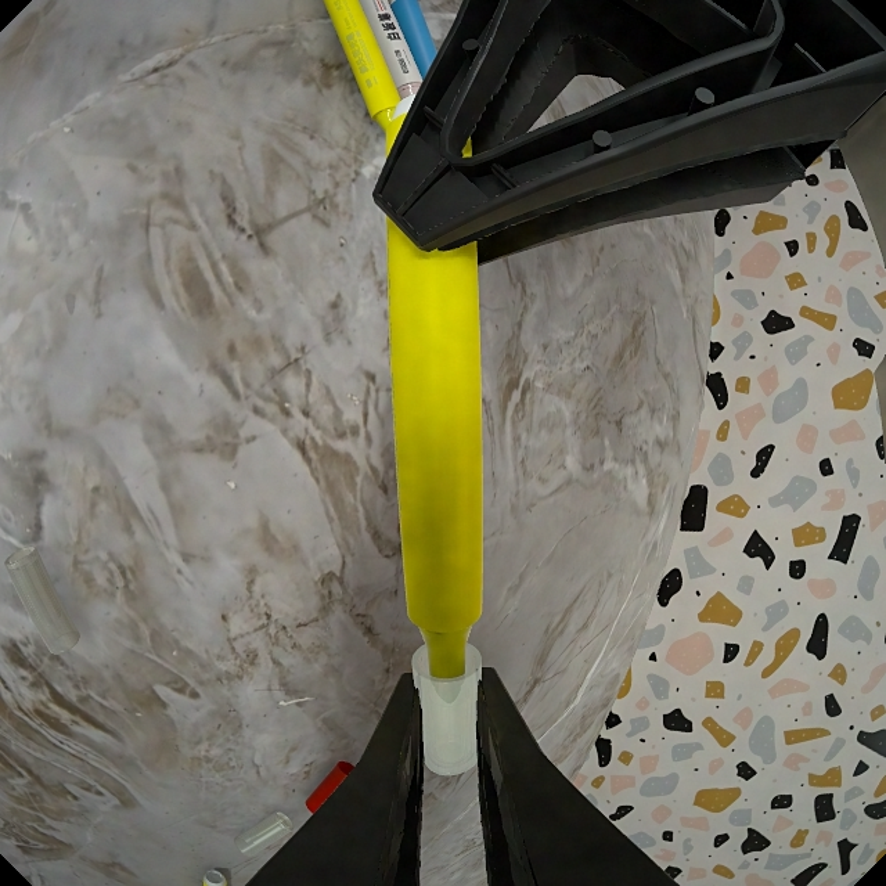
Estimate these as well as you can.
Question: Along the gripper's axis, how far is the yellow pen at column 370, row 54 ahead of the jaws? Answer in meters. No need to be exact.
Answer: Around 0.11 m forward.

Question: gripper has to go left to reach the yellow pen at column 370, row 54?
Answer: Yes.

